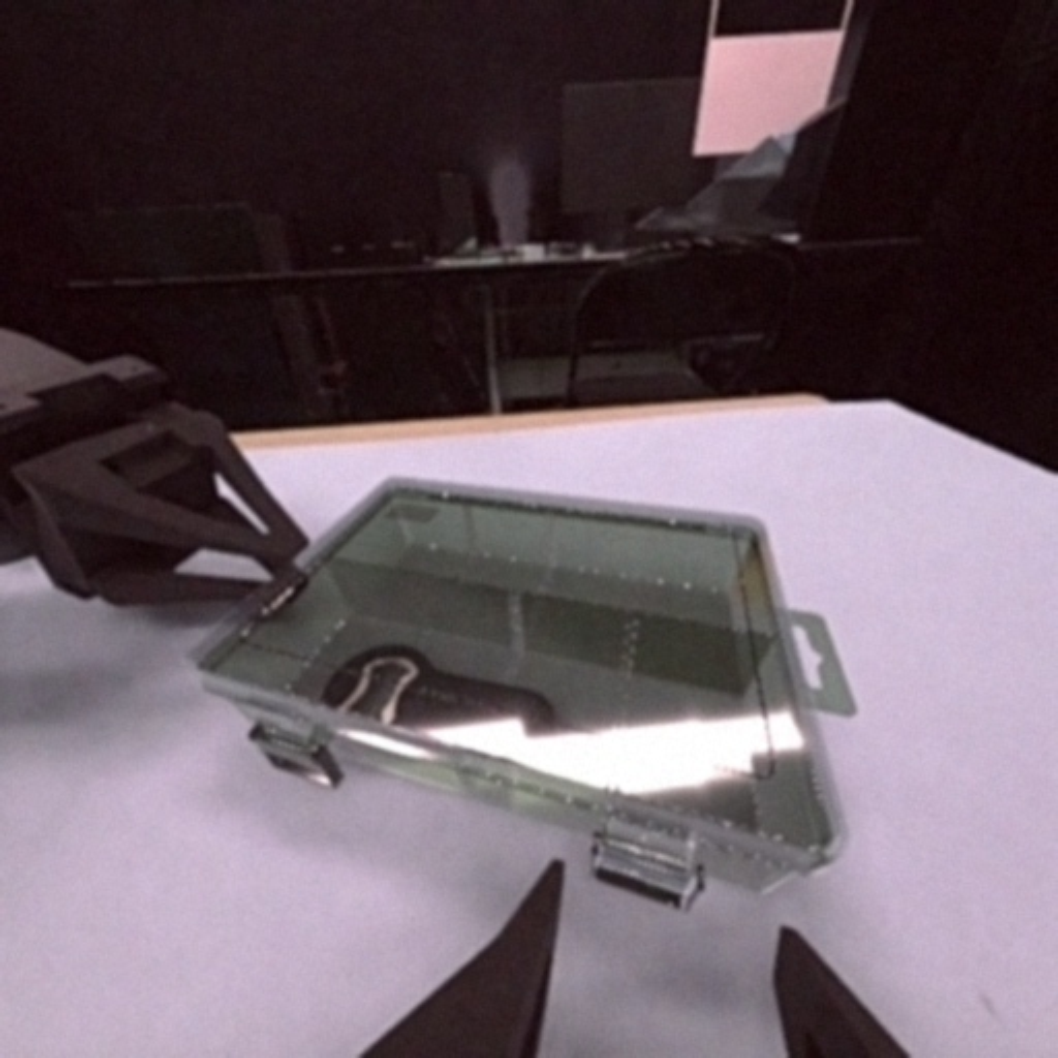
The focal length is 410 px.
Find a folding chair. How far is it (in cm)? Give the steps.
Location: (676, 300)
Edges: (572, 329), (786, 314)
Size in pixels = √((786 - 572)² + (329 - 314)²) = 215 px
Physical size ≈ 44.9 cm
Depth = focal length · physical size / size in pixels = 410 · 44.9 / 215 = 85.6 cm
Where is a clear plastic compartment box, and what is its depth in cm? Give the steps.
Location: (490, 618)
Edges: (287, 562), (828, 752)
Size in pixels = √((828 - 287)² + (752 - 562)²) = 573 px
Physical size ≈ 19.7 cm
Depth = focal length · physical size / size in pixels = 410 · 19.7 / 573 = 14.1 cm
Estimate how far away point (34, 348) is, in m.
0.177
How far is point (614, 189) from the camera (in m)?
1.429
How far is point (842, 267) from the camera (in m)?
1.052
